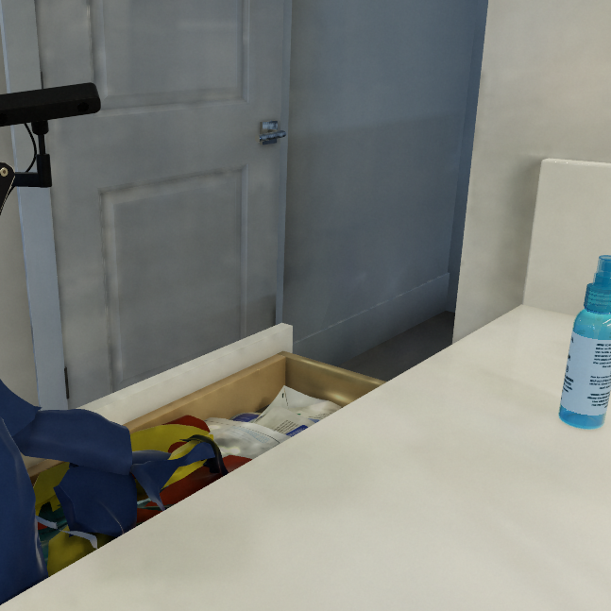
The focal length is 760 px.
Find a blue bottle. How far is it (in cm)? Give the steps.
Pixel: (580, 374)
Edges: (580, 428), (603, 290)
Size in the image = sqrt((603 - 580)^2 + (428 - 290)^2) = 140 px
True size: about 10.3 cm
Distance from the camera = focal length * true size / size in the image = 760 * 10.3 / 140 = 55.9 cm
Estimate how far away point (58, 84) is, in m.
1.775
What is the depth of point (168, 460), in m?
0.692
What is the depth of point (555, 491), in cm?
47.5
